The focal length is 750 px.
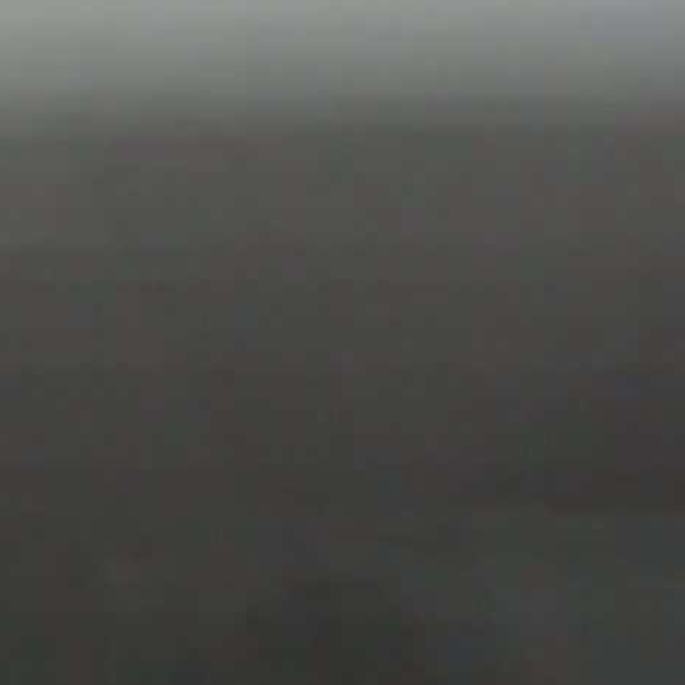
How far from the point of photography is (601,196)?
0.024m

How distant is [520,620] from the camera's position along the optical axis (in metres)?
0.019

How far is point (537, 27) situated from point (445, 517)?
0.017m

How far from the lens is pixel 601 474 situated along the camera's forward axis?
0.066ft

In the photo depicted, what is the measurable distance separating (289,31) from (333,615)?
0.019 meters

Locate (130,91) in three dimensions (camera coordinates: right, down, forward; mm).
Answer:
(-7, -9, 25)

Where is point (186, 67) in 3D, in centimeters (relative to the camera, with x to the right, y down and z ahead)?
(-0.5, -0.9, 2.6)

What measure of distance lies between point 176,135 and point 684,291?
0.054ft

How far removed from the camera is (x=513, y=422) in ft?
0.068

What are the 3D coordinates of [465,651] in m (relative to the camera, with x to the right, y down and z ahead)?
(0.003, 0.008, 0.018)

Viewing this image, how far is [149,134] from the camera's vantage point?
0.025 m

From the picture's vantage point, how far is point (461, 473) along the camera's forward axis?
0.020 meters

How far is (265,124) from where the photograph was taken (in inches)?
0.98

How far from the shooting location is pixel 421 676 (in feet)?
0.059

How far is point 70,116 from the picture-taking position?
0.025 m
